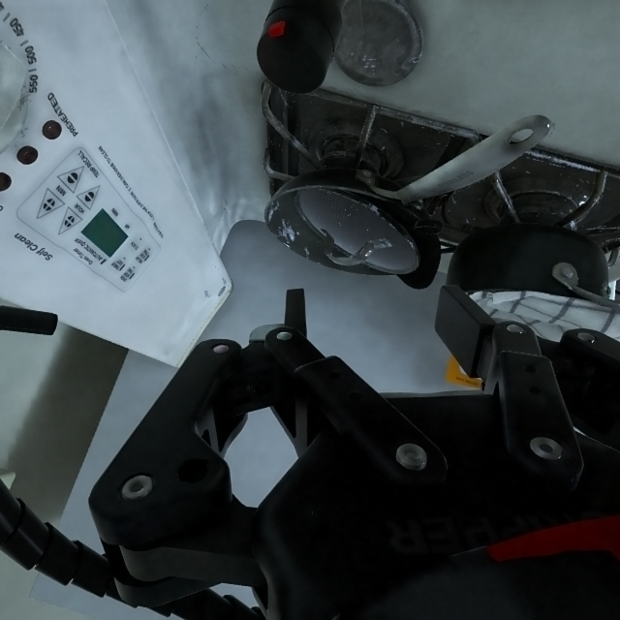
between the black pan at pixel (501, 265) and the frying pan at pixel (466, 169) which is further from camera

the black pan

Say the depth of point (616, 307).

34.2 centimetres

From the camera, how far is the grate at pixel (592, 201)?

36.4 centimetres

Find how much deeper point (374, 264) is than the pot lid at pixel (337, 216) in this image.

9.8 centimetres

